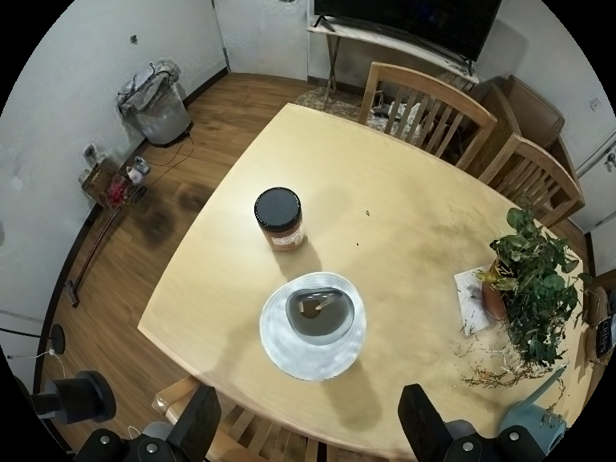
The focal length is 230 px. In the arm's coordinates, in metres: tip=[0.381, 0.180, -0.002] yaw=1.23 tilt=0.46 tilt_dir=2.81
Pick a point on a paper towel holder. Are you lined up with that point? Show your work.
Paper towel holder: at (334, 294)
Where the gripper would land: (309, 374)
Error right in the picture ≈ 0.016 m
Error up in the picture ≈ 0.053 m
Picture right, in the arm's axes = (cos(yaw), sin(yaw)) = (cos(1.23), sin(1.23)) = (0.334, 0.942)
Picture up, in the arm's axes = (-sin(yaw), cos(yaw)) = (-0.942, 0.334)
Move = error right · picture right + error up · picture up = 0.016 · (0.334, 0.942) + 0.053 · (-0.942, 0.334) = (-0.045, 0.033) m
Target = tip + move = (0.381, 0.180) + (-0.045, 0.033) = (0.336, 0.213) m
Length of the move = √((-0.045)² + 0.033²) = 0.056 m
Lined up (within 0.02 m)? 0.056 ≥ 0.02, so no
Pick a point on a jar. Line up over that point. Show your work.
Jar: at (286, 240)
Where the gripper would land: (309, 374)
Error right in the picture ≈ -0.037 m
Error up in the picture ≈ 0.167 m
Picture right, in the arm's axes = (cos(yaw), sin(yaw)) = (cos(1.23), sin(1.23)) = (0.334, 0.942)
Picture up, in the arm's axes = (-sin(yaw), cos(yaw)) = (-0.942, 0.334)
Move = error right · picture right + error up · picture up = -0.037 · (0.334, 0.942) + 0.167 · (-0.942, 0.334) = (-0.170, 0.021) m
Target = tip + move = (0.381, 0.180) + (-0.170, 0.021) = (0.211, 0.201) m
Length of the move = √((-0.170)² + 0.021²) = 0.171 m
Lined up before the move (within 0.02 m)? 0.171 ≥ 0.02, so no
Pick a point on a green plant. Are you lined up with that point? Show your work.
Green plant: at (530, 270)
Where the gripper would land: (309, 374)
Error right in the picture ≈ 0.404 m
Error up in the picture ≈ 0.069 m
Picture right, in the arm's axes = (cos(yaw), sin(yaw)) = (cos(1.23), sin(1.23)) = (0.334, 0.942)
Picture up, in the arm's axes = (-sin(yaw), cos(yaw)) = (-0.942, 0.334)
Move = error right · picture right + error up · picture up = 0.404 · (0.334, 0.942) + 0.069 · (-0.942, 0.334) = (0.070, 0.404) m
Target = tip + move = (0.381, 0.180) + (0.070, 0.404) = (0.451, 0.584) m
Length of the move = √(0.070² + 0.404²) = 0.410 m
Lined up (within 0.02 m)? 0.410 ≥ 0.02, so no
